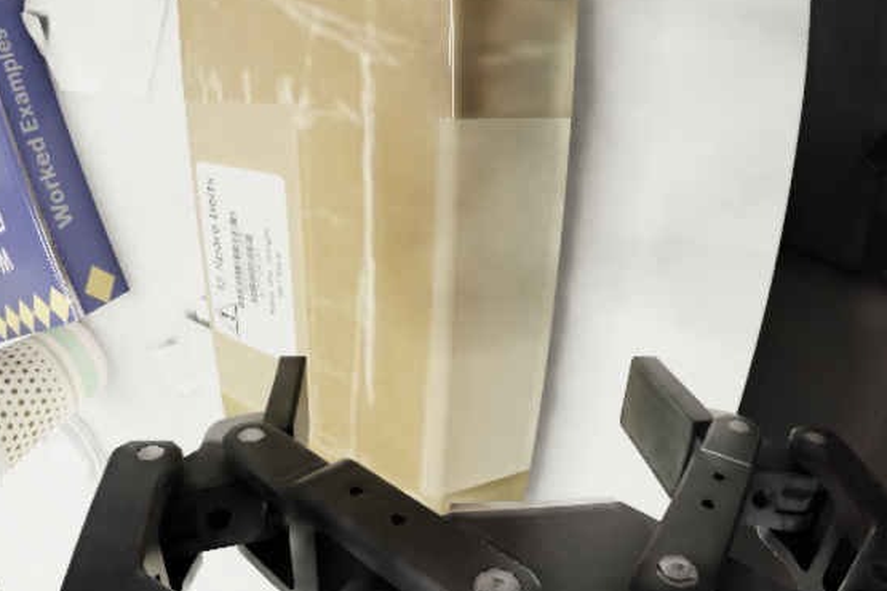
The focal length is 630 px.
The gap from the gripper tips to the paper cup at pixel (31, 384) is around 31.4cm.
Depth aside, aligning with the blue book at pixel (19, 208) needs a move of 22.9cm left and 2.4cm up.
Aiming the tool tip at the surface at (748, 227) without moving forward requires 10.4cm right and 3.8cm up.
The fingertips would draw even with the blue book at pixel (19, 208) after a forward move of 17.6cm.
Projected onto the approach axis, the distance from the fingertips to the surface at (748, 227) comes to 3.1cm.
